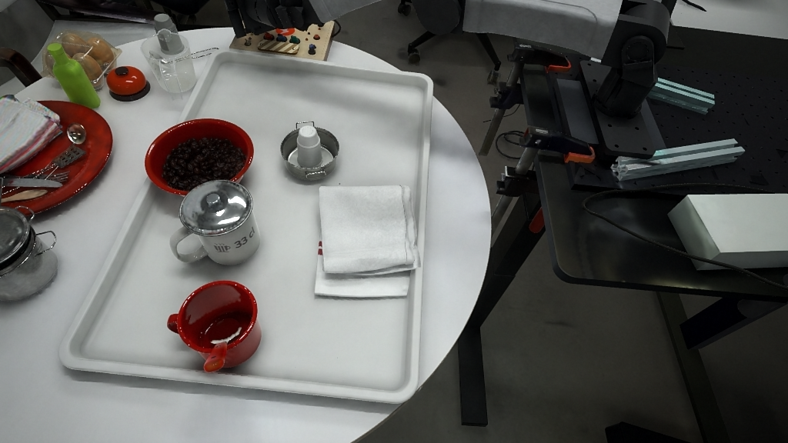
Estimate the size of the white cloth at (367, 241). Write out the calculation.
True size: about 16.8 cm
Opposite edges: (367, 186), (367, 296)
Apparent size = 296 - 186 = 110 px
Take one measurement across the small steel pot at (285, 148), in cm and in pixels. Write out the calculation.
True size: about 10.2 cm
Opposite edges: (284, 136), (334, 168)
Apparent size = sqrt((334 - 284)^2 + (168 - 136)^2) = 59 px
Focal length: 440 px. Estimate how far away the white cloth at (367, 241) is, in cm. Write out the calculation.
Distance from the camera = focal length * true size / apparent size = 440 * 16.8 / 110 = 67.2 cm
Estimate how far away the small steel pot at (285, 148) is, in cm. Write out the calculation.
Distance from the camera = focal length * true size / apparent size = 440 * 10.2 / 59 = 76.1 cm
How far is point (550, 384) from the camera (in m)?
1.343
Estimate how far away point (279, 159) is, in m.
0.780
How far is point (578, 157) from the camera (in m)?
0.621
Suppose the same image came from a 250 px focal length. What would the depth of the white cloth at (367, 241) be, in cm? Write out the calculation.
Distance from the camera = focal length * true size / apparent size = 250 * 16.8 / 110 = 38.2 cm
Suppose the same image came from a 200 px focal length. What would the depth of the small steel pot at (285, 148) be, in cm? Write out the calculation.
Distance from the camera = focal length * true size / apparent size = 200 * 10.2 / 59 = 34.6 cm
